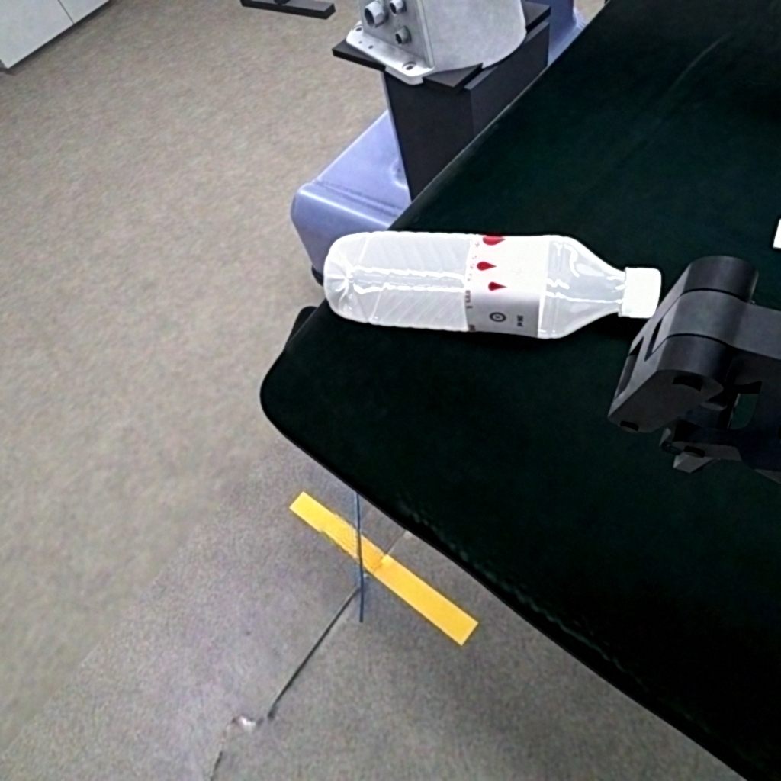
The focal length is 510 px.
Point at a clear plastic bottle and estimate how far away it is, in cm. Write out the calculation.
Location: (505, 283)
Opposite edges: (324, 281), (636, 289)
Span in pixels = √((636 − 324)² + (289 − 281)²) = 312 px
True span ≈ 21.1 cm
Depth = focal length × true span ÷ span in pixels = 510 × 21.1 ÷ 312 = 34.5 cm
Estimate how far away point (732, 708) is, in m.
0.246
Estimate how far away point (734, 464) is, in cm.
30.2
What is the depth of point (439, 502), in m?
0.327
